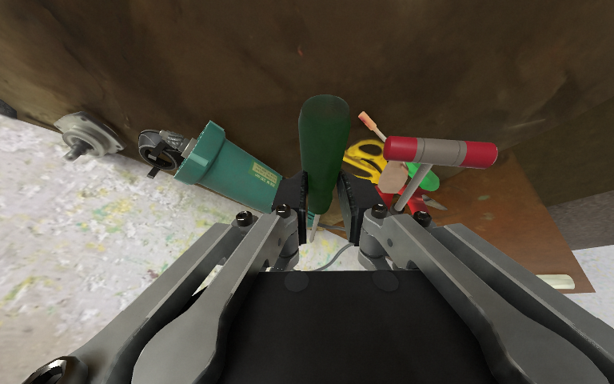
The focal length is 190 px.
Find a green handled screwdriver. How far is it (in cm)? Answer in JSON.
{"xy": [317, 120], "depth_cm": 8.0}
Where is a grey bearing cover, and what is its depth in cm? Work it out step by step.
Pixel: (97, 145)
Edge pixels: (85, 112), (94, 157)
Size in pixels = sqrt((94 - 85)^2 + (157 - 112)^2) = 46 px
Physical size ≈ 6.3 cm
Depth = focal length * physical size / size in pixels = 190 * 6.3 / 46 = 26.0 cm
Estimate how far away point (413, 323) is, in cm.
3.6
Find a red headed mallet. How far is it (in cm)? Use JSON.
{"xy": [426, 152], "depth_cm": 19.3}
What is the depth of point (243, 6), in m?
0.157
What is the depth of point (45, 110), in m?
0.257
